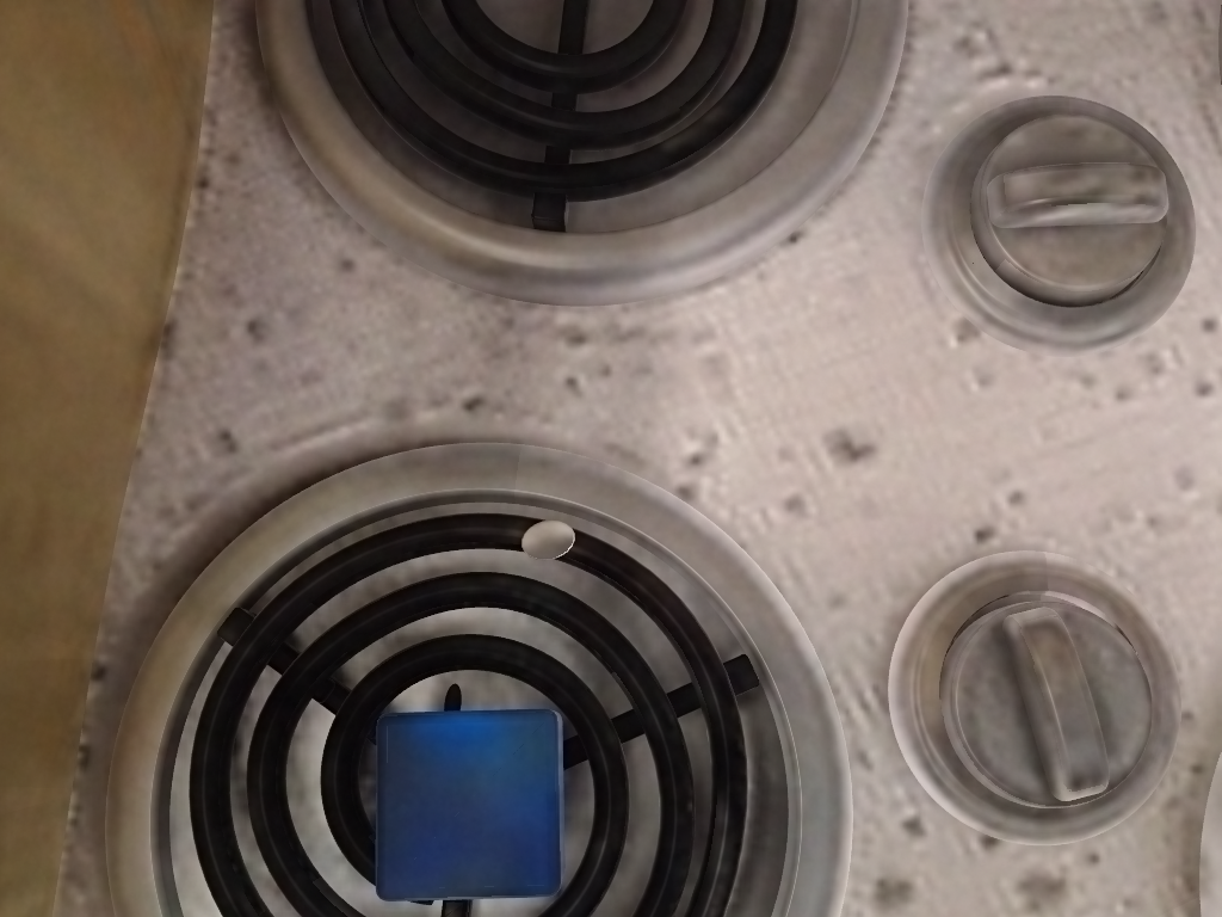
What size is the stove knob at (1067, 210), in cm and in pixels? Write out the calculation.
Actual size ~ 3.8 cm
Edge pixels: (1000, 278), (1137, 141)
Size in the image = sqrt((1137 - 1000)**2 + (278 - 141)**2) = 194 px
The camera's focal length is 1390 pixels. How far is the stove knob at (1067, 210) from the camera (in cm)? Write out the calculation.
Distance = focal length * actual size / size in the image = 1390 * 3.8 / 194 = 27.2 cm
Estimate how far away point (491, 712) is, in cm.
21.7
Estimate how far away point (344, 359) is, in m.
0.277
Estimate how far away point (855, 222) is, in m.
0.283
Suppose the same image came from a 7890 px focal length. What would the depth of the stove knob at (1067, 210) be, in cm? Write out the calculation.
Distance = focal length * actual size / size in the image = 7890 * 3.8 / 194 = 154.5 cm
